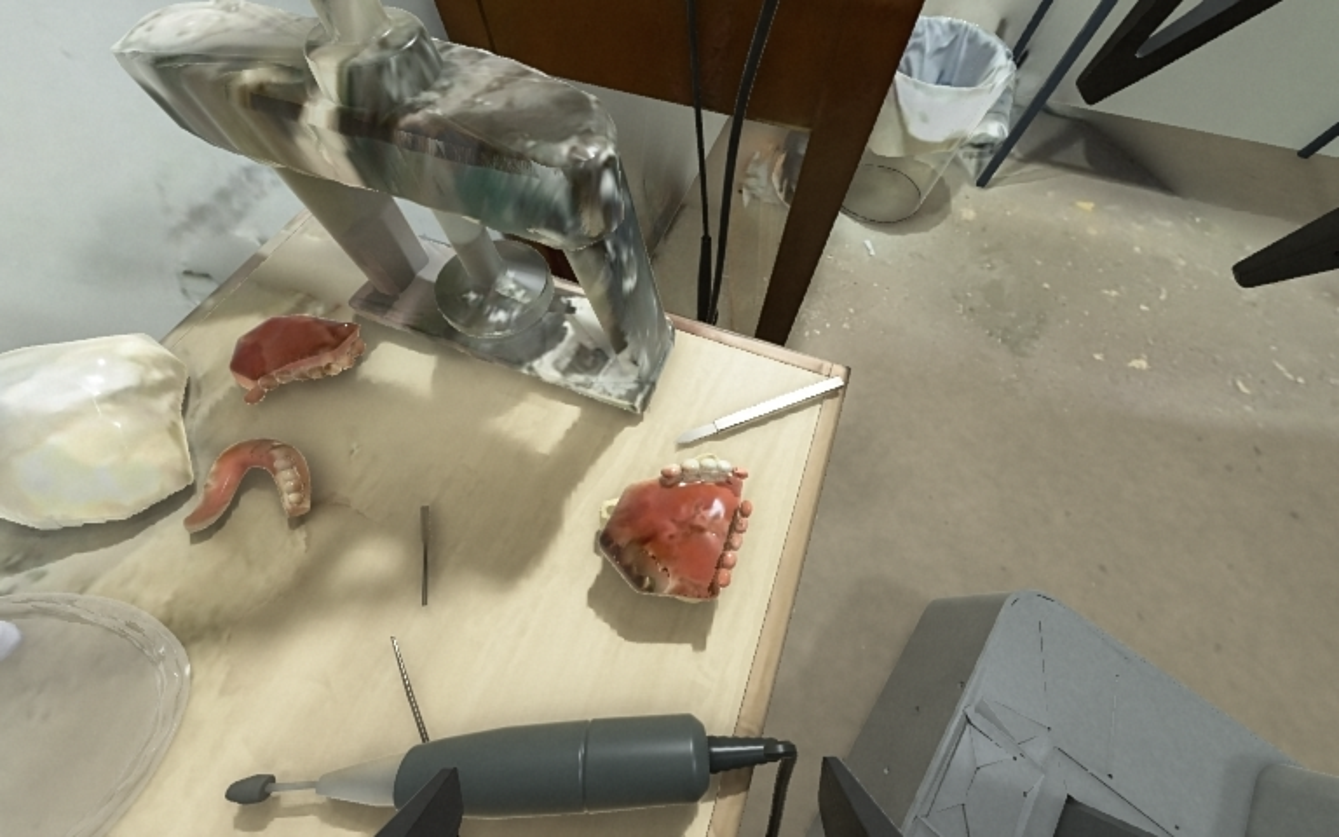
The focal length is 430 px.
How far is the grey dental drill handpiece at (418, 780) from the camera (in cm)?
14.9
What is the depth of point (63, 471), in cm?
18.1
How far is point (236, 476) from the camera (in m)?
0.206
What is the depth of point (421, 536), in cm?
19.9
